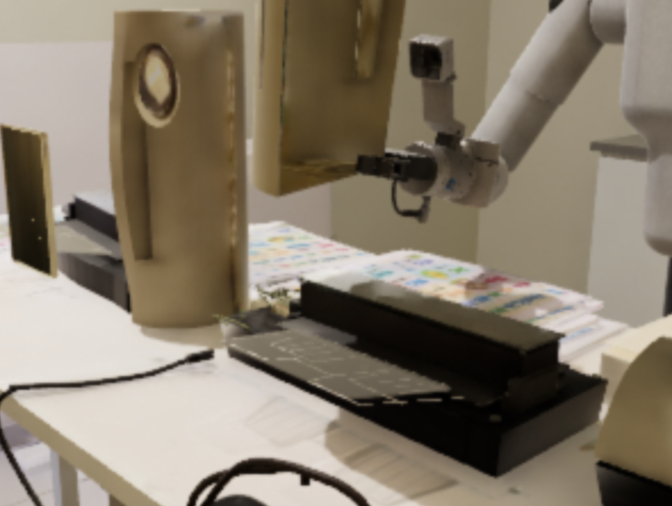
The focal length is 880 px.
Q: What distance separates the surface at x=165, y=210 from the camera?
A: Around 102.0 cm.
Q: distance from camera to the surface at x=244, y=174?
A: Around 107.7 cm.
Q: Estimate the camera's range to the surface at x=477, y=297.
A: Around 107.7 cm.
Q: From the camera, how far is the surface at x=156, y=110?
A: Around 52.1 cm.
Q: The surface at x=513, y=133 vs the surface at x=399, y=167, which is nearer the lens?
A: The surface at x=399, y=167.
